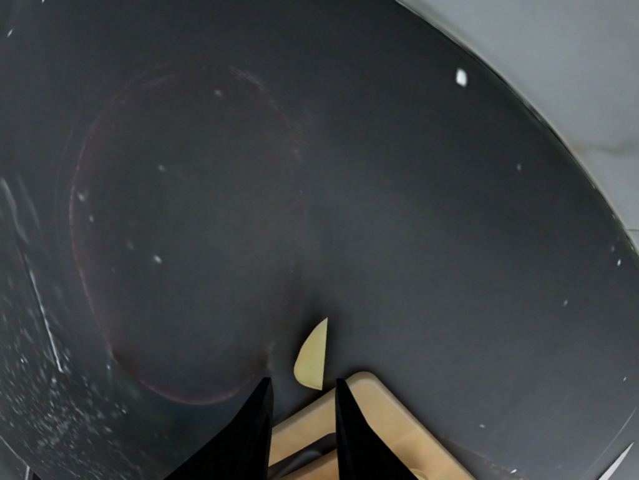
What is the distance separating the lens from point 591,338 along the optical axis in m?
0.18

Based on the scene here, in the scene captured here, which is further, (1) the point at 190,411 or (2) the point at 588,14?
(1) the point at 190,411

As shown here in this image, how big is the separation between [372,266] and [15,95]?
33.5 centimetres

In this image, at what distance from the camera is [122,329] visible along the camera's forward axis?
180mm

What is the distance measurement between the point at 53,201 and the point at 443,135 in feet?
0.89

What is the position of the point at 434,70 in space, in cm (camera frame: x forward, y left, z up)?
(17.0, -7.2, 10.6)

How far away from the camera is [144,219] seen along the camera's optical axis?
6.90 inches

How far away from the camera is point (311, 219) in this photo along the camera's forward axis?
176 mm

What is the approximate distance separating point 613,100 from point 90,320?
1.161ft

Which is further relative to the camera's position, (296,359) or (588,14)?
(296,359)

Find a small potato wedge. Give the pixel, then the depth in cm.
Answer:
[315, 359], 17.3 cm

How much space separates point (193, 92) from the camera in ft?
0.56

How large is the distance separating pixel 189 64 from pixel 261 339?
0.18 meters

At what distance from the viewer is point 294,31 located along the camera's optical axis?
168 millimetres

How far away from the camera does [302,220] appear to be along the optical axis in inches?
6.91

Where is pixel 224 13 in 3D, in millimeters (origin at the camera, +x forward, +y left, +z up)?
(167, 63, 150)

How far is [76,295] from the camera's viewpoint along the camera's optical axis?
178 mm
